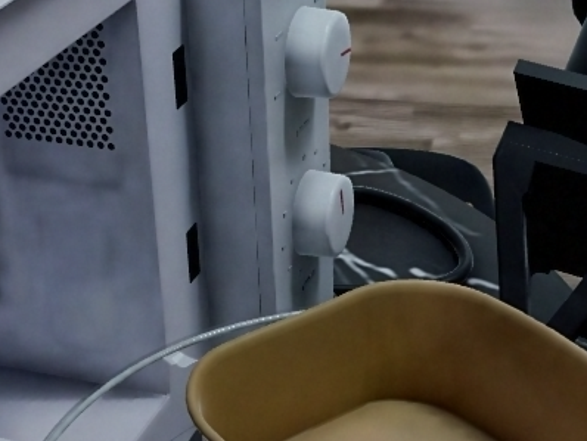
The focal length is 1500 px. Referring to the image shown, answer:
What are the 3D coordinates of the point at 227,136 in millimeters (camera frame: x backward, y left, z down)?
(-618, 27, -35)

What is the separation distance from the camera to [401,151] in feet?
5.29

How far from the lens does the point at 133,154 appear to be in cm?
58.5

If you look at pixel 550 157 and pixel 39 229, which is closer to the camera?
pixel 550 157

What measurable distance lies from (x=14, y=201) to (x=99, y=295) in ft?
0.17

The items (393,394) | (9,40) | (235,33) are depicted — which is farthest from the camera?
(235,33)

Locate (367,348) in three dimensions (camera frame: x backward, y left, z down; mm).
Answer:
(-495, -25, 42)

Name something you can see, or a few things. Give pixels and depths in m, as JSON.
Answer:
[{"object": "black power cord", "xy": [447, 232], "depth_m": 0.844}]

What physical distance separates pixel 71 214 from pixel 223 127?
71 mm

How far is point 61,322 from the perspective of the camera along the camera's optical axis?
639mm

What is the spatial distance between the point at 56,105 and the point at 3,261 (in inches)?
3.21

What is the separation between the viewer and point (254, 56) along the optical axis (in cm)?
59.7

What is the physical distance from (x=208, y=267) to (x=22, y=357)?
0.09 m

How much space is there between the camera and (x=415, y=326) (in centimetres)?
49.5

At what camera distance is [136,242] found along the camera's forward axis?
604 mm

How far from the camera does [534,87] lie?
1.772 ft

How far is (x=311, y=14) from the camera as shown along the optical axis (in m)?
0.62

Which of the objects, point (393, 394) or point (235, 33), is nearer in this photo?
point (393, 394)
